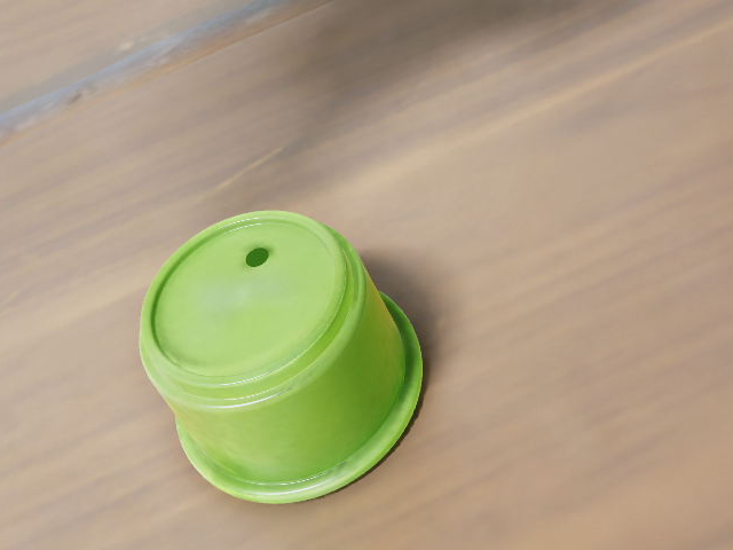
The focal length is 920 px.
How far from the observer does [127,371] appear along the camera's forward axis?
0.646 ft

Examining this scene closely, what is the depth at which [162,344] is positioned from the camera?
0.517 feet

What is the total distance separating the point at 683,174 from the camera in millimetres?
189

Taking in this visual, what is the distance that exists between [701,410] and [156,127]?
157 millimetres

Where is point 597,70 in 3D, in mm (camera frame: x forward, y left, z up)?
(215, -54, 48)

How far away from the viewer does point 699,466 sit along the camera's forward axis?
0.496 feet

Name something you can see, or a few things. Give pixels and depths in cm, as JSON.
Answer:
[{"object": "green cup", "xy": [246, 351], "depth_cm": 15.2}]

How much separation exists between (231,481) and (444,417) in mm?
41

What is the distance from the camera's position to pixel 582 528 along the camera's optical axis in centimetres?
15.0

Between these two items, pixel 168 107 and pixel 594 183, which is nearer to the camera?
pixel 594 183

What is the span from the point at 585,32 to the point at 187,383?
135 mm

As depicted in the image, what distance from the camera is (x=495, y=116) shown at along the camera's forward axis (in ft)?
0.705

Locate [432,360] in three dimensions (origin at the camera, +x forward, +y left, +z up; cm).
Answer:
(17.8, -1.3, -1.6)

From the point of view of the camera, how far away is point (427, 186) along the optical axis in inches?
8.15

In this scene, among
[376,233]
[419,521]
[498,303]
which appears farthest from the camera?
[376,233]

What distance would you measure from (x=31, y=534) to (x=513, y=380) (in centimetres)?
9.7

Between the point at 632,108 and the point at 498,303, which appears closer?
the point at 498,303

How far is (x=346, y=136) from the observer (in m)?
0.224
